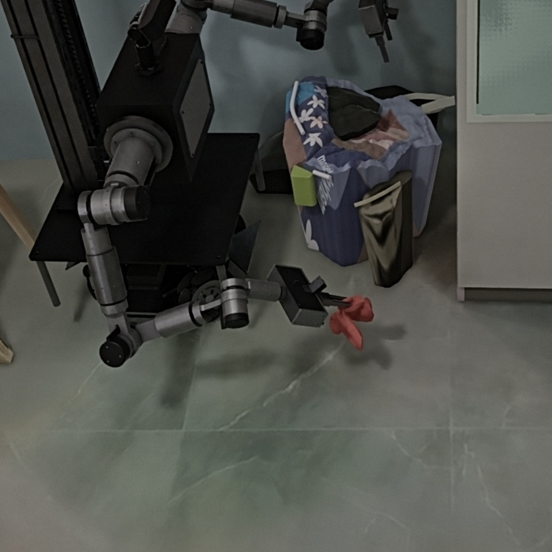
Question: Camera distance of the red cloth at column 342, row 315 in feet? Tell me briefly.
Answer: Estimated at 8.1 feet.

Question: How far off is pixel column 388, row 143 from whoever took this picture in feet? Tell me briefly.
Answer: 8.8 feet or so.

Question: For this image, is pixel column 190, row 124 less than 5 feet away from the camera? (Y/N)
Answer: N

